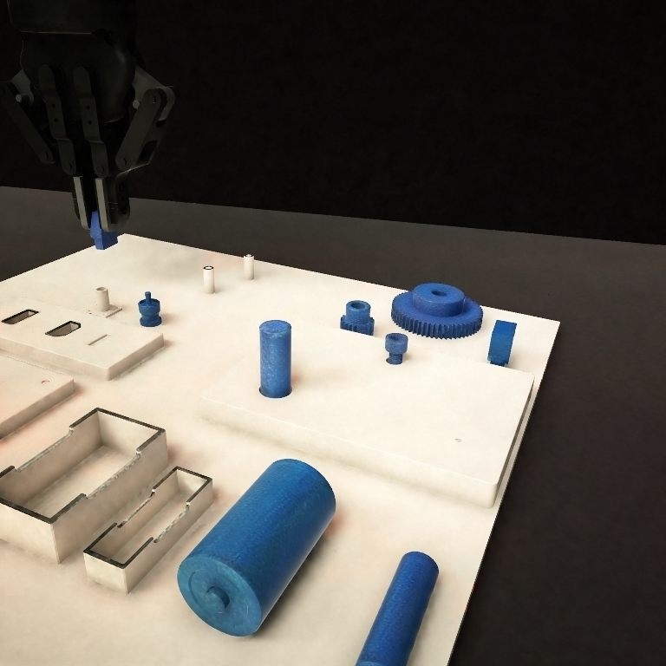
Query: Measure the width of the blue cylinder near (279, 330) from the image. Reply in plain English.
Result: Looks like 15 mm.
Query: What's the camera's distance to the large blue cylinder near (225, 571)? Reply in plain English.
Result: It's about 204 mm away.
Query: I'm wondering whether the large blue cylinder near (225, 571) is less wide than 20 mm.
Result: No
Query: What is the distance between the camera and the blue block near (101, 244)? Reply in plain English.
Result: It's about 456 mm away.
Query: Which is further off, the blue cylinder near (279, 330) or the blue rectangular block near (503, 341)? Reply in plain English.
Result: I'd go with the blue rectangular block.
